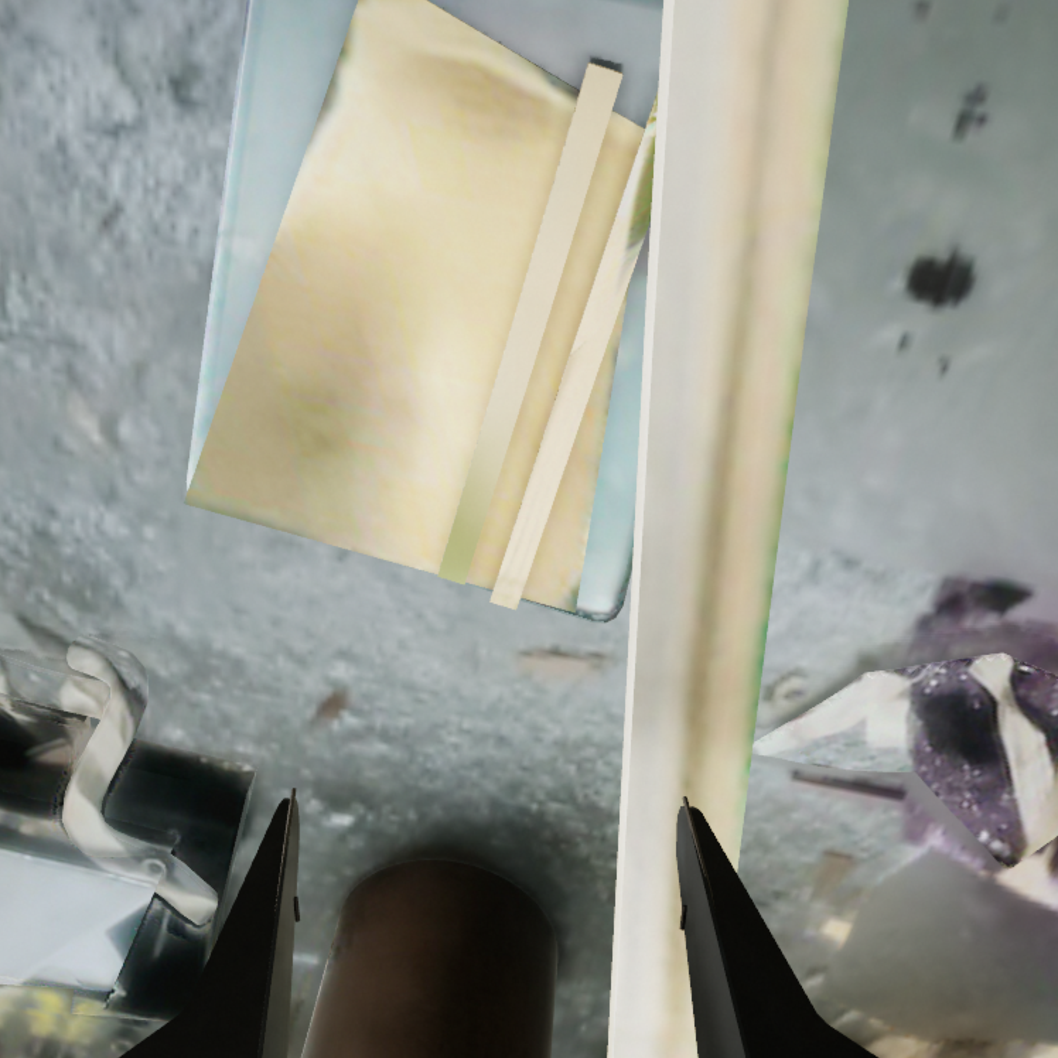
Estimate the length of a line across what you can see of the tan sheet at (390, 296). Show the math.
True size ≈ 25.1 cm
Endpoints: (310, 538), (479, 31)
Size in the image = √((479 - 310)² + (538 - 31)²) = 534 px
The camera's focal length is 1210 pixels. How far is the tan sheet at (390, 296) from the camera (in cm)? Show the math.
Distance = focal length × true size / size in the image = 1210 × 25.1 / 534 = 56.9 cm
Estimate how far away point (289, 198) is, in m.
0.542
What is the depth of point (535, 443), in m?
0.584
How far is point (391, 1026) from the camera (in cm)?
81.2
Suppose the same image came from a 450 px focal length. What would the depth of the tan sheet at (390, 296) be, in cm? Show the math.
Distance = focal length × true size / size in the image = 450 × 25.1 / 534 = 21.2 cm
